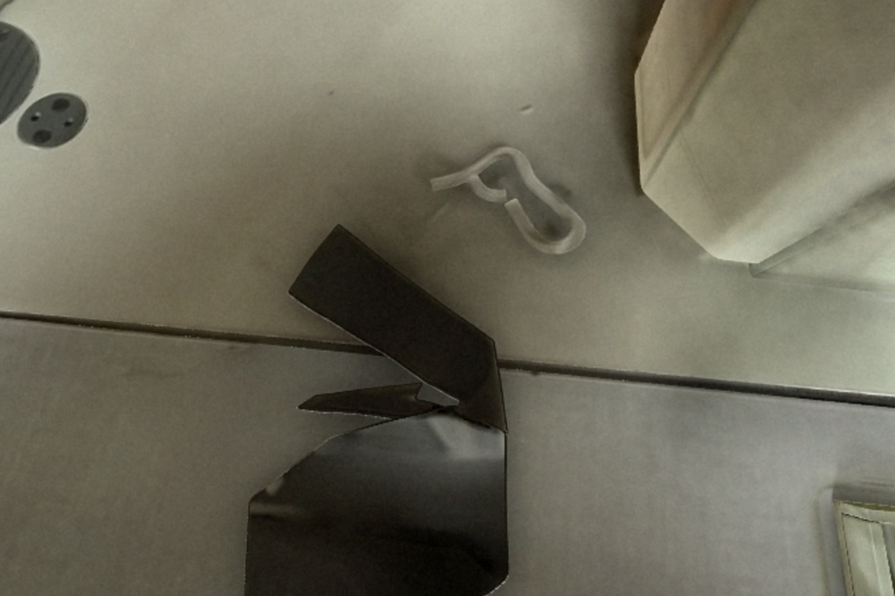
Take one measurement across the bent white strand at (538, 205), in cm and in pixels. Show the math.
Actual size ≈ 4.8 cm
Edge pixels: (468, 166), (585, 232)
Size in pixels = sqrt((585 - 468)^2 + (232 - 166)^2) = 134 px
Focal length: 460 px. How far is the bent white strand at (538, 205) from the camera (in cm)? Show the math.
Depth = focal length * actual size / size in pixels = 460 * 4.8 / 134 = 16.5 cm
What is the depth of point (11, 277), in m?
0.159
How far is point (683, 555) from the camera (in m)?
0.130
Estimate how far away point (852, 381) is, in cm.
14.6
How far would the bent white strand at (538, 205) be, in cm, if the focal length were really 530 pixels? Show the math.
Depth = focal length * actual size / size in pixels = 530 * 4.8 / 134 = 19.0 cm
